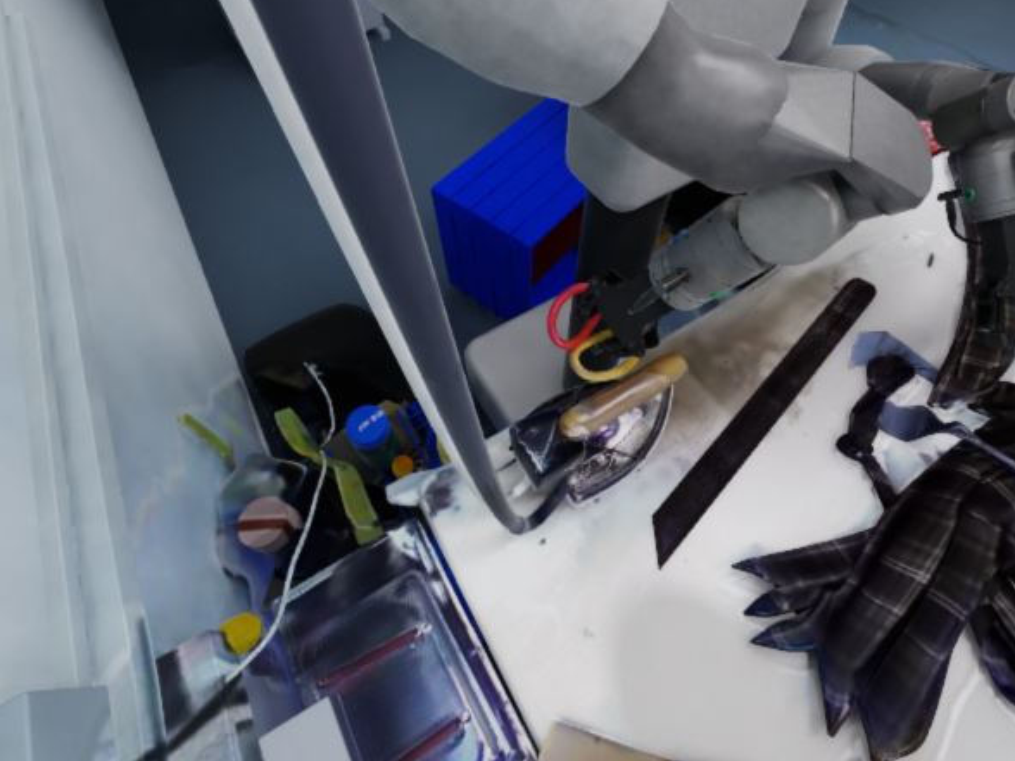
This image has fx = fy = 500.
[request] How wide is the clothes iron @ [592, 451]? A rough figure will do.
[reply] 14 cm
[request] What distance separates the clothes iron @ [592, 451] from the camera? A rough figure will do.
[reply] 65 cm
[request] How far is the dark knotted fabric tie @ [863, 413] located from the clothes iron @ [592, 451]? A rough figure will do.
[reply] 38 cm
